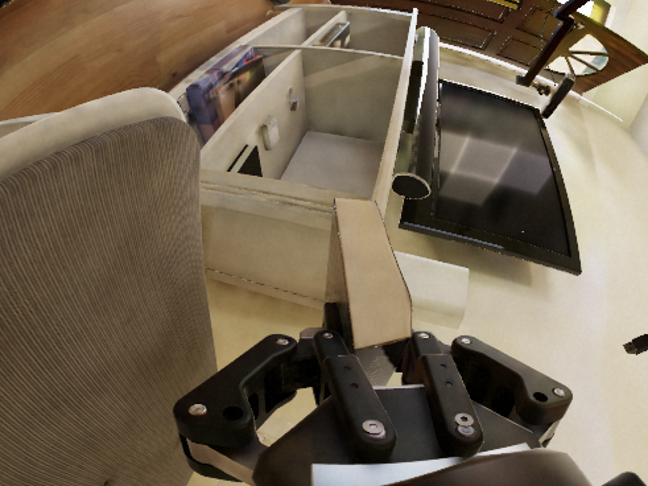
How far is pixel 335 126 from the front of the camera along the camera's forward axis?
3.020 feet

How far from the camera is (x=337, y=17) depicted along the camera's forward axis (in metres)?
0.95

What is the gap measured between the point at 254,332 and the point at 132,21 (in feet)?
2.65

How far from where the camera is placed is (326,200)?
378 millimetres

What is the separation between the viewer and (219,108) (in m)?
0.67

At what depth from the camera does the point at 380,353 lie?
0.11 metres

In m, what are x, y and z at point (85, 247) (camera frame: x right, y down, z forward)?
(-0.121, 0.000, 0.121)

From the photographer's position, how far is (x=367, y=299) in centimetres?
12.4

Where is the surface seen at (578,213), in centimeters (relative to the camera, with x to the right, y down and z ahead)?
(99.7, -13.6, 90.0)

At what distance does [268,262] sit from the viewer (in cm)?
51.1

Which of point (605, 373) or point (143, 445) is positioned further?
point (605, 373)

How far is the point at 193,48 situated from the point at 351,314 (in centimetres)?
96.7

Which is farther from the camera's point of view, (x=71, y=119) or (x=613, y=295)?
(x=613, y=295)

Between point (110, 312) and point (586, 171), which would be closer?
point (110, 312)

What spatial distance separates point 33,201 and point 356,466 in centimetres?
15.4

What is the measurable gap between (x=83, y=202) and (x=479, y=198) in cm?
82.1

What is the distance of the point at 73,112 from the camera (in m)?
0.11
